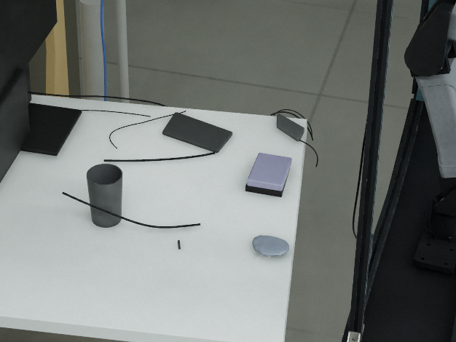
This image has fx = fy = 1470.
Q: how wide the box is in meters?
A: roughly 0.07m
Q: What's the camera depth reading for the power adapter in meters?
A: roughly 2.79m
